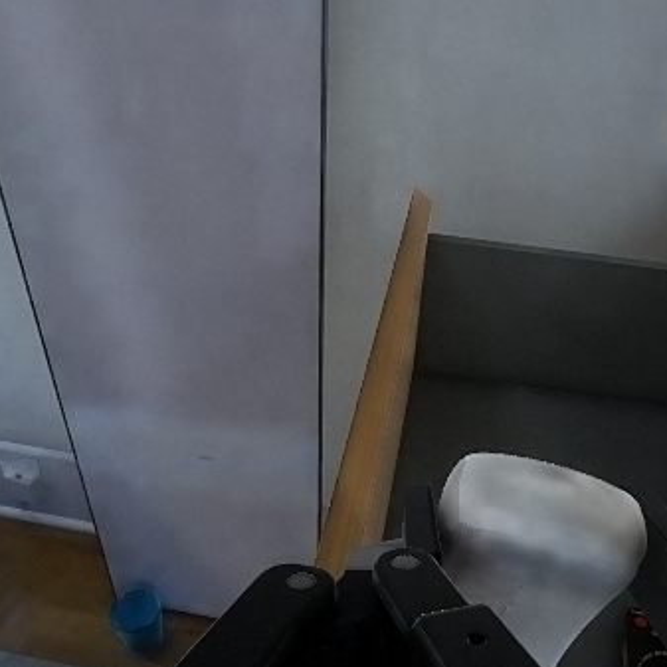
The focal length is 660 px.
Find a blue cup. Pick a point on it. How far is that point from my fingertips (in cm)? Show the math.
Where the fingertips would meet: pixel (519, 519), depth ≈ 16.8 cm
Blue cup: pixel (137, 620), depth ≈ 104.8 cm
Ahead = object depth - fingertip depth = 104.8 - 16.8 = 88.0 cm
Right of the fingertips ≈ -44.1 cm
Down from the fingertips ≈ 28.3 cm
Distance = sqrt(ahead^2 + right^2 + down^2) = sqrt(88.0^2 + (-44.1)^2 + 28.3^2) = 102.4 cm
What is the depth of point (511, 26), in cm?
57.2
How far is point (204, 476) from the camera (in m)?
0.879
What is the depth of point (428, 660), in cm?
9.2
